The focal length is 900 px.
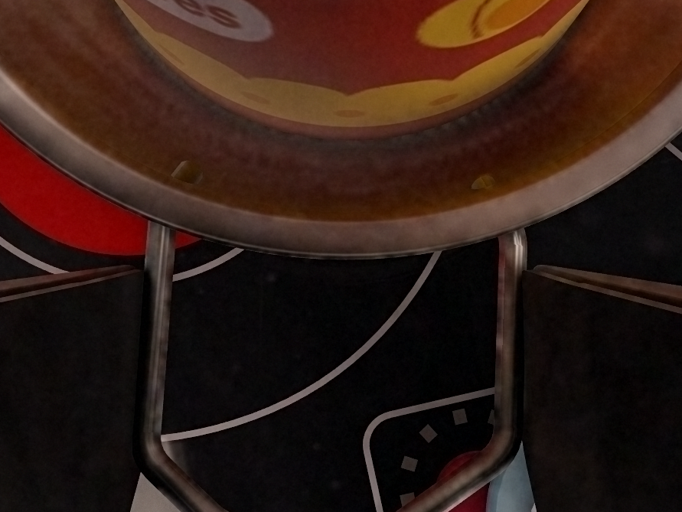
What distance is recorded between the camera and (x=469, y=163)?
0.332 feet

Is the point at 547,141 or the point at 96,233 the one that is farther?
the point at 96,233

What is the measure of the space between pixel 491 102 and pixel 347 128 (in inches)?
0.76

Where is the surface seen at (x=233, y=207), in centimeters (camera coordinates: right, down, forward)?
(-1.0, -0.5, 8.4)

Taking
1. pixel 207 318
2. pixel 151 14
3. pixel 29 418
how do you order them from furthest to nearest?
1. pixel 207 318
2. pixel 151 14
3. pixel 29 418

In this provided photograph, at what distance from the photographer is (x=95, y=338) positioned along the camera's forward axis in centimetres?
6.9

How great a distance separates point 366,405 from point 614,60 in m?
0.06

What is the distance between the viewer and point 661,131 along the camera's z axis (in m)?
0.09

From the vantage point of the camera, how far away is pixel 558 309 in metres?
0.07

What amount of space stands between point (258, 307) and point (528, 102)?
0.165ft

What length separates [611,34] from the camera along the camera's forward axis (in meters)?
0.10

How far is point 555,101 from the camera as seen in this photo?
0.10 meters

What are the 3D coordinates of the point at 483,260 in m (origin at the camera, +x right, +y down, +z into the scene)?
(0.021, 0.001, 0.132)

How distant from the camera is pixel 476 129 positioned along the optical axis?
10.7 cm

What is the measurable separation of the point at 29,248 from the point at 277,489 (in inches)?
2.00

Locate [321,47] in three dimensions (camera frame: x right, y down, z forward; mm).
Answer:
(-2, -17, 72)

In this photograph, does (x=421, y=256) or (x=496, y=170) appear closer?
(x=496, y=170)

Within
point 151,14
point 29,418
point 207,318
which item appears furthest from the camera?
point 207,318

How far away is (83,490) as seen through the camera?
68 millimetres

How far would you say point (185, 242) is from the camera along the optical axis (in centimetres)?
13.2

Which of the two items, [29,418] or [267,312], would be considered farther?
[267,312]

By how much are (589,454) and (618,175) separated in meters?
0.03
